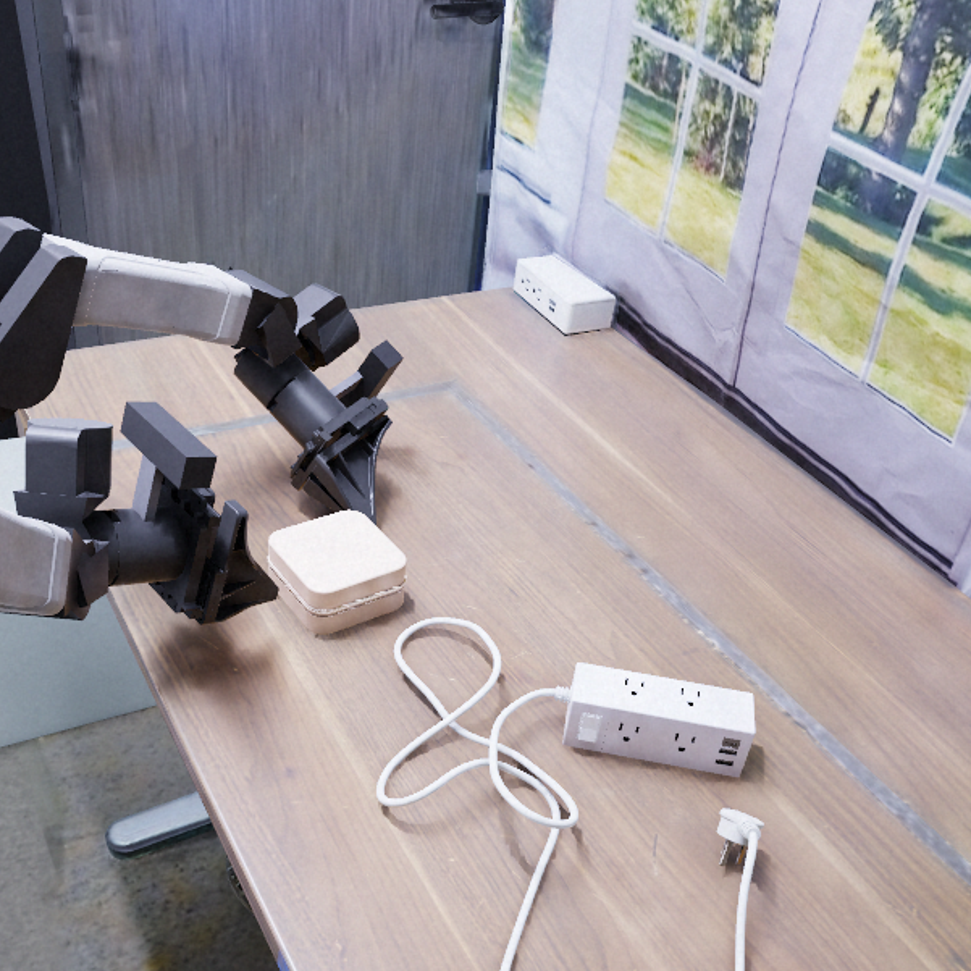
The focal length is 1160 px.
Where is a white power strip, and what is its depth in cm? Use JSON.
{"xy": [650, 719], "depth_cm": 88.3}
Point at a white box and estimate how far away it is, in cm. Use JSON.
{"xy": [572, 290], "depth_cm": 148.0}
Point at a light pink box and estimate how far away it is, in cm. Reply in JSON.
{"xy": [332, 567], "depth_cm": 98.8}
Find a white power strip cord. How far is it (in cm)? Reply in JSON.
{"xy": [739, 821], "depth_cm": 81.7}
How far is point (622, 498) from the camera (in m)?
1.200
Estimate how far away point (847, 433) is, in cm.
119.5
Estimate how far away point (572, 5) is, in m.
1.383
